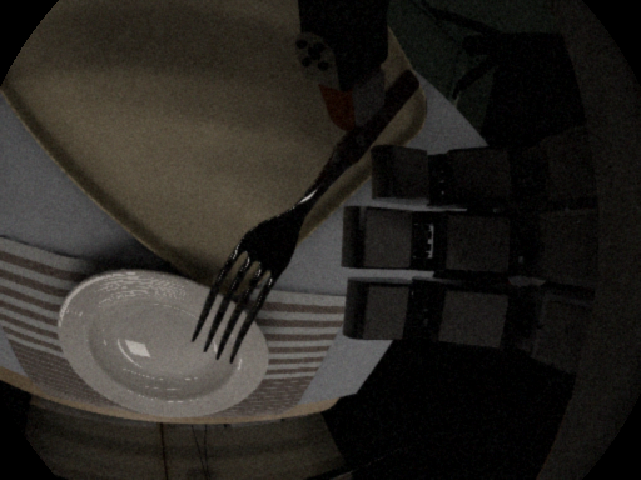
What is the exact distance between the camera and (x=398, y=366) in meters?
1.529

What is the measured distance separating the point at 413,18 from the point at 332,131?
113.7 cm

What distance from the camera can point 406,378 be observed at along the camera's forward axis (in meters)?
1.444

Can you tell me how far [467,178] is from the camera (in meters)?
0.109

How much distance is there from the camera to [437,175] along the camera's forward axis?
128 millimetres

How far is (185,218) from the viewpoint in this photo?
16.6 centimetres

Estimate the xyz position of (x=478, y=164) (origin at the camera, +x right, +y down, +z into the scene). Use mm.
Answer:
(82, -39, 105)

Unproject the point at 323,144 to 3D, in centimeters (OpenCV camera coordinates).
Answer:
(0.3, -7.7, 18.6)

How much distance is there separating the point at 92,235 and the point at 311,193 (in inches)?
7.25

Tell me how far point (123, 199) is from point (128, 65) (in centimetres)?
9.8

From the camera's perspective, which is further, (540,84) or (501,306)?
(540,84)

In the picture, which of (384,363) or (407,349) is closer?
(407,349)

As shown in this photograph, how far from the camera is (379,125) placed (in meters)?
0.121

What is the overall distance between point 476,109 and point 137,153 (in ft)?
5.188

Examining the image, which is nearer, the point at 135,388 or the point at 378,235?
the point at 378,235

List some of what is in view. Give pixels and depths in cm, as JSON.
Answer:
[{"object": "fork", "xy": [264, 238], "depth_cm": 10.1}]

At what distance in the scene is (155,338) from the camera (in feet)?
0.605

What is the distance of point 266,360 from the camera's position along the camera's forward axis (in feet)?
0.708
